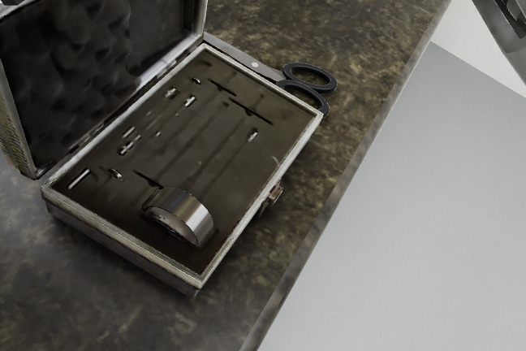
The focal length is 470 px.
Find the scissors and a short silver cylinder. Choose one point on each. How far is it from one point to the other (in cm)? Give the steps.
Scissors: at (279, 77), depth ≈ 49.0 cm
Short silver cylinder: at (200, 226), depth ≈ 33.5 cm
Difference in the image plane ≈ 16.4 cm
Depth difference = 49.0 - 33.5 = 15.5 cm
Straight-line distance = √(difference in the image plane² + depth difference²) = √(16.4² + 15.5²) = 22.6 cm
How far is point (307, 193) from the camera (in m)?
0.436
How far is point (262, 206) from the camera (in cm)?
38.0
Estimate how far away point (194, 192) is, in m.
0.361
